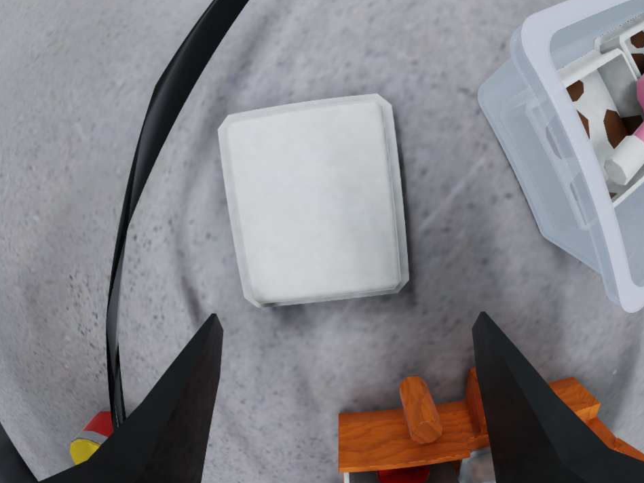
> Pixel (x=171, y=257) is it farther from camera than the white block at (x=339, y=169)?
Yes
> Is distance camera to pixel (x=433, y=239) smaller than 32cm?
Yes
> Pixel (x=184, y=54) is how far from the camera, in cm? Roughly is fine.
About 11cm
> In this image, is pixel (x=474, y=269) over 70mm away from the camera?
Yes
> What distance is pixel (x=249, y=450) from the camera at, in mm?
About 183mm
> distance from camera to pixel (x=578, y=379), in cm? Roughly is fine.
About 17cm
